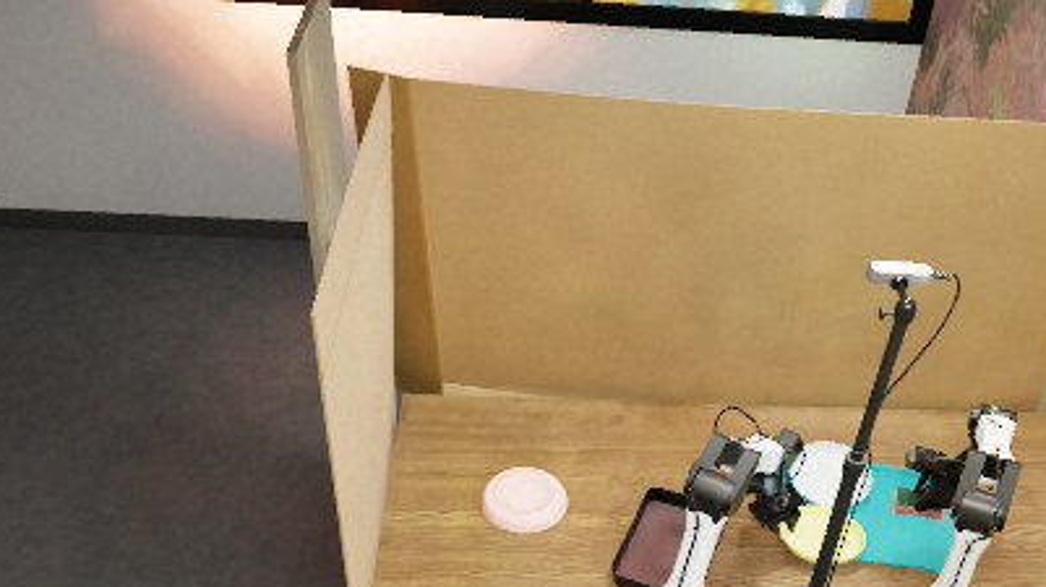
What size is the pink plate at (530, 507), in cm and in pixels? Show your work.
True size ≈ 18.5 cm
Edge pixels: (479, 499), (567, 499)
Size in pixels = 567 − 479 = 88 px
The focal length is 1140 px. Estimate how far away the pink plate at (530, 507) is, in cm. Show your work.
Distance = focal length × true size / size in pixels = 1140 × 18.5 / 88 = 239.7 cm
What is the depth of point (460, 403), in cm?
266.4
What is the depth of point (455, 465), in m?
2.510
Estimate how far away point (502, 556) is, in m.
2.327
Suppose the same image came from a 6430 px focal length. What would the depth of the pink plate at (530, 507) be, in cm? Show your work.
Distance = focal length × true size / size in pixels = 6430 × 18.5 / 88 = 1351.8 cm
